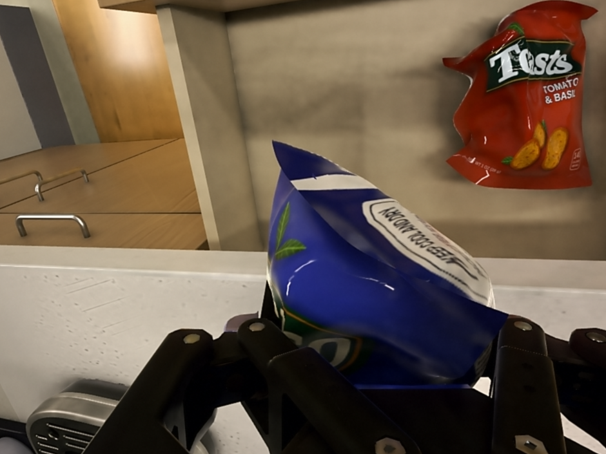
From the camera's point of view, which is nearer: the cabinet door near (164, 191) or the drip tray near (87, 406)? The drip tray is closer.
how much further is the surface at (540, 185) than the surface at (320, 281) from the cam Around 0.222 m deeper.
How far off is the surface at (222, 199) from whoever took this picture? Around 0.373 m.
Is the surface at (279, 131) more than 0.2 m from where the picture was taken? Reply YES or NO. YES
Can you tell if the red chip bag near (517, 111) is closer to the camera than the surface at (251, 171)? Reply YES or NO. YES
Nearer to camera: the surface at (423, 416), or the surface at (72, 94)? The surface at (423, 416) is the nearer one.
